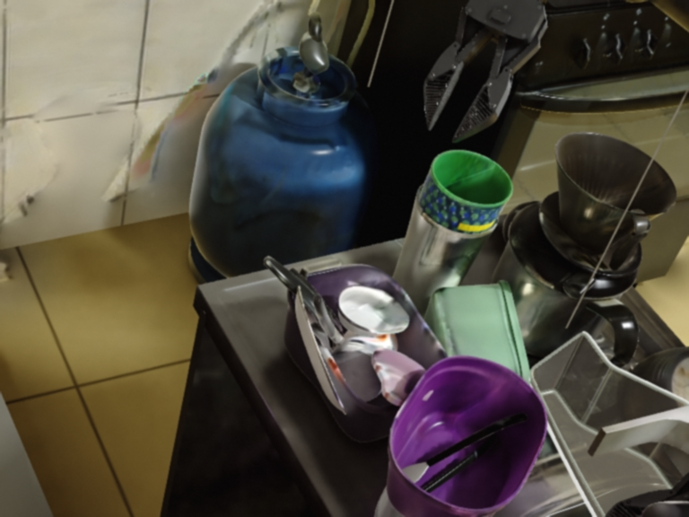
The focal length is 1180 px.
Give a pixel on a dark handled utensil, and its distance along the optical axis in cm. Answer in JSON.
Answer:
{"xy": [318, 302], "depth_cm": 116.2}

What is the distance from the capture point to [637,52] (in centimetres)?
206.6

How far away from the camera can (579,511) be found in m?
1.265

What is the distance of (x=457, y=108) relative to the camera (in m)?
2.151

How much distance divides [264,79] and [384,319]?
1001 millimetres

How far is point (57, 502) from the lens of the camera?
204.7 centimetres

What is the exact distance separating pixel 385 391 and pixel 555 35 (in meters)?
0.950

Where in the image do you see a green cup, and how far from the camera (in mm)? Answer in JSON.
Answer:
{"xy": [466, 198], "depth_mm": 1370}

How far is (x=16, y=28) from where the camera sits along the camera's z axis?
6.849ft

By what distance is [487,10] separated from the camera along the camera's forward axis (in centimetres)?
128.0

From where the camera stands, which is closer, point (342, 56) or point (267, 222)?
point (267, 222)

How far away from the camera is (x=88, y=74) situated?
2.239 meters

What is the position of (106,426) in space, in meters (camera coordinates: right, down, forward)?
(-0.441, 0.312, 2.183)

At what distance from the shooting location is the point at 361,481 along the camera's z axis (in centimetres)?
121.9

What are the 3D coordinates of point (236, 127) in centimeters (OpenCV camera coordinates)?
(-20.4, -24.6, 221.9)

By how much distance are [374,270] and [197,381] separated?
275 millimetres

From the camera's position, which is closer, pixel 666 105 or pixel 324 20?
pixel 666 105

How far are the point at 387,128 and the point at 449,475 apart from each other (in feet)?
4.260
